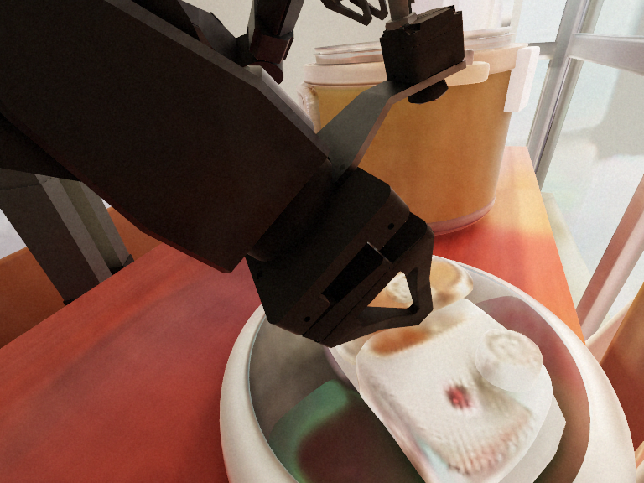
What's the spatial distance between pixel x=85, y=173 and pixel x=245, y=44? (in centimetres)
82.8
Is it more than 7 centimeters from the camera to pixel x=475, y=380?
Yes.
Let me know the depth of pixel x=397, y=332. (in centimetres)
18.5
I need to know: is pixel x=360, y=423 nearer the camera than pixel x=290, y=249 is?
No.
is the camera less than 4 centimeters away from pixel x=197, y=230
No.
